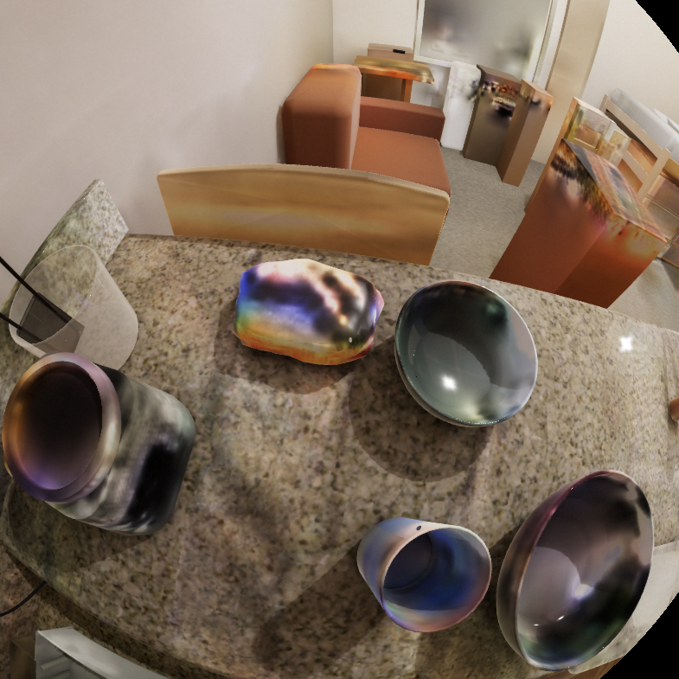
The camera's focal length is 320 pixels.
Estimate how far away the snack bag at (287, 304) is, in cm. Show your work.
True size ≈ 14.2 cm
Endpoints: (239, 292), (374, 328)
Size in pixels = √((374 − 239)² + (328 − 292)²) = 140 px
Depth = focal length × true size / size in pixels = 320 × 14.2 / 140 = 32.5 cm
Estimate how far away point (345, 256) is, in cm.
40.4
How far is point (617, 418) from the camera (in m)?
0.255
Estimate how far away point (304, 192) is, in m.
0.393
